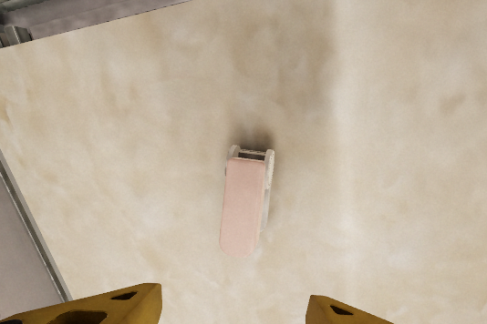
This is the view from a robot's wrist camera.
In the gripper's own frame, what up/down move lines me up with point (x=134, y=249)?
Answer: down: 2.7 in
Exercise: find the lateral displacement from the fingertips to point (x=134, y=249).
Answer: left: 4.3 in
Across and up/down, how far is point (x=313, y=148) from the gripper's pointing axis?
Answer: right: 1.7 in, up: 1.3 in
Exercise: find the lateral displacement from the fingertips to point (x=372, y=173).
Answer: right: 3.2 in
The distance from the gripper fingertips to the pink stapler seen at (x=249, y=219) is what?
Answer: around 2.5 in
